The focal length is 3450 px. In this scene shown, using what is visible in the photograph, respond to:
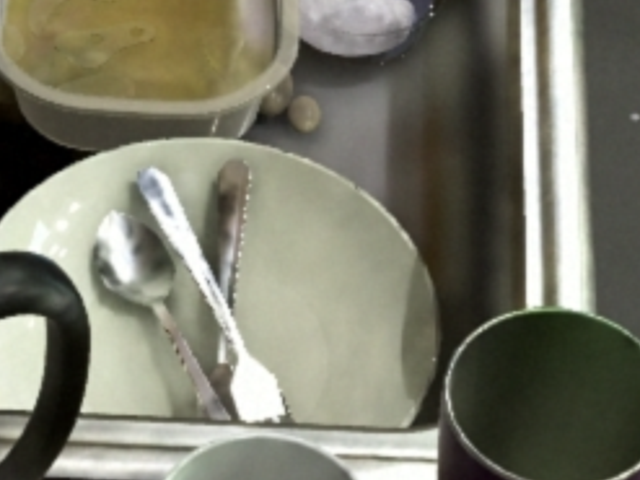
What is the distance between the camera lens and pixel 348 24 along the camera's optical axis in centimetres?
172.1

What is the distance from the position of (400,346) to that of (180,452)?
0.707 ft

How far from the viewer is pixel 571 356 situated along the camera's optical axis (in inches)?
50.70

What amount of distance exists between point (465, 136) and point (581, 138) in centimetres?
16.3

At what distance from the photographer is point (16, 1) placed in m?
1.70

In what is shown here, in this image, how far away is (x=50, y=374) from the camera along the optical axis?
1.30 m

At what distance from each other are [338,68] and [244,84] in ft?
0.27

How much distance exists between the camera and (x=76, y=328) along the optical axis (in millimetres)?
1261

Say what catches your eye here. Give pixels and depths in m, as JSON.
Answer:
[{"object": "purple tumbler", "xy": [537, 439], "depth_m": 1.325}, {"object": "fork", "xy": [257, 382], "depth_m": 1.579}]

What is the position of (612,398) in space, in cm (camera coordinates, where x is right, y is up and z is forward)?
(10.9, -5.9, 129.1)

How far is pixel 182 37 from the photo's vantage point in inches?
66.59

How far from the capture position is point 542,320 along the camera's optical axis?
4.178 feet

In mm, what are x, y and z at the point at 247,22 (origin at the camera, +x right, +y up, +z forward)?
(-36, 107, 1701)

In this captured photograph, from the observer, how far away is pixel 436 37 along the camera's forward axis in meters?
1.75
